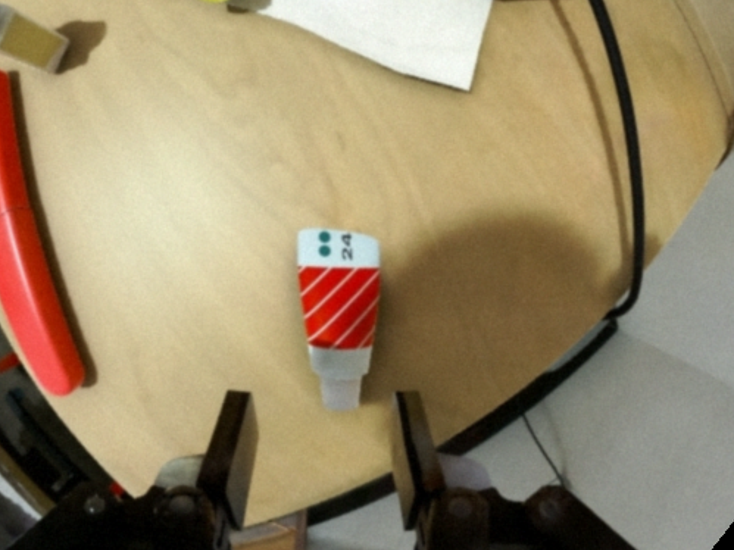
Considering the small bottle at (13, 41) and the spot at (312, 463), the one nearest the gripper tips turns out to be the spot at (312, 463).
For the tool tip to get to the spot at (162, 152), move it 0.075 metres to the left, 0.077 metres up and 0.068 metres forward.
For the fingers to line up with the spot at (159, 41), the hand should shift 0.082 metres to the left.
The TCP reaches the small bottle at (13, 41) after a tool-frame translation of 0.150 metres to the left, 0.141 metres up and 0.038 metres forward.
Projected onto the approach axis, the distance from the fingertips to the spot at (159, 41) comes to 0.077 metres.
